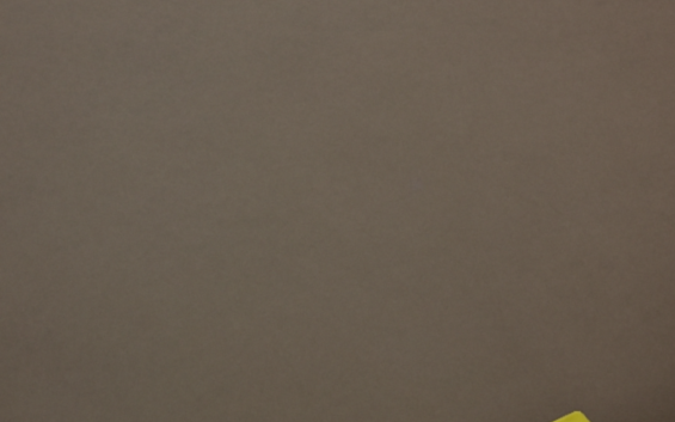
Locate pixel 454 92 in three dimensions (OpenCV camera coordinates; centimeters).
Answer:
(4.6, -4.7, 62.7)

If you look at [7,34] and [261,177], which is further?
[7,34]

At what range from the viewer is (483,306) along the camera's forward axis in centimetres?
54.4

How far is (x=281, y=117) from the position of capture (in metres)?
0.62

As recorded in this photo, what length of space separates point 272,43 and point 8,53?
4.32 inches

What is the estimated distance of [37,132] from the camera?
61.9 centimetres

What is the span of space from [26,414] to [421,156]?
0.18 metres

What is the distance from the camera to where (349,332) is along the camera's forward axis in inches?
21.15

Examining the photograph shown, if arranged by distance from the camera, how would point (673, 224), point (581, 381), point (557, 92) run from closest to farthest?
point (581, 381) → point (673, 224) → point (557, 92)

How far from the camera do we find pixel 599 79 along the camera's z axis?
0.63 metres

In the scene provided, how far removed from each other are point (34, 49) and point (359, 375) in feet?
0.74

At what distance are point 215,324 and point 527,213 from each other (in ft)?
0.40

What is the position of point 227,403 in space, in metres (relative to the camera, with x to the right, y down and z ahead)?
(-0.036, 0.063, 0.517)

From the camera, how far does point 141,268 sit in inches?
22.16

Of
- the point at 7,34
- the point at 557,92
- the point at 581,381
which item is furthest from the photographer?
the point at 7,34

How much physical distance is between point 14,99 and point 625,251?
9.80 inches

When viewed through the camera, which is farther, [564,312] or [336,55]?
[336,55]

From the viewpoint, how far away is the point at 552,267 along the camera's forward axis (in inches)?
21.89

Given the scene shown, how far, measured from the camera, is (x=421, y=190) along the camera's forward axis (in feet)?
1.93

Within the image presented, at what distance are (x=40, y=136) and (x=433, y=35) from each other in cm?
16.5

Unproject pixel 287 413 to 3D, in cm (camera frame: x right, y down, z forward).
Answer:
(-1.6, 6.5, 51.3)

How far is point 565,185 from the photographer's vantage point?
0.59 meters

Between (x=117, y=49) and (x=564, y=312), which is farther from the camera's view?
(x=117, y=49)
